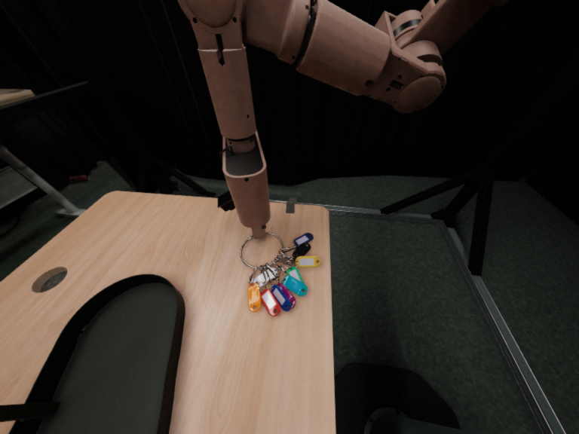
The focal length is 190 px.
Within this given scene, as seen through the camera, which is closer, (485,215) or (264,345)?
(264,345)

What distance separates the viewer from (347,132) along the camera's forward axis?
4.601 ft

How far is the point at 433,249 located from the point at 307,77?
127.3 centimetres

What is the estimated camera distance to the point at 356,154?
150.8 cm

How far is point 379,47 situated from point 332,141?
129.7cm

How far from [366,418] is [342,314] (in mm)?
340

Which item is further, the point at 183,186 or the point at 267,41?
the point at 183,186

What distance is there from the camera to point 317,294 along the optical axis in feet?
1.063

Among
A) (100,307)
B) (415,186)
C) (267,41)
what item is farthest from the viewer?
(415,186)

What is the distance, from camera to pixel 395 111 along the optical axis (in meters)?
1.320

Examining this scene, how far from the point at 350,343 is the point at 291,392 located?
717 millimetres

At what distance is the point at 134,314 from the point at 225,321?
149 mm

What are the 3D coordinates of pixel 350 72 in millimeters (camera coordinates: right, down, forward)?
(72, -171, 224)

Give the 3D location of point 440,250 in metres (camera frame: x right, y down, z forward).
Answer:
(0.910, 0.202, 1.139)

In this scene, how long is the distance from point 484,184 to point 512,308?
61.7 centimetres

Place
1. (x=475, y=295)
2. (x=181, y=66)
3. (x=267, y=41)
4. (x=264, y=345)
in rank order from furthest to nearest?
(x=181, y=66), (x=475, y=295), (x=264, y=345), (x=267, y=41)

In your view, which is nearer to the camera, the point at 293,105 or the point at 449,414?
the point at 449,414

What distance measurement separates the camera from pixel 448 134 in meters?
1.393

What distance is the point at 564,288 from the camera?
0.978m

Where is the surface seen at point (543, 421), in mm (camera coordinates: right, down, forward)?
(849, 683, 631)

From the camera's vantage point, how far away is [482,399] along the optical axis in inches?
27.58

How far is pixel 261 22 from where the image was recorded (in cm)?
20.2

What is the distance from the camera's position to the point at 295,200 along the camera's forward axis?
501 millimetres
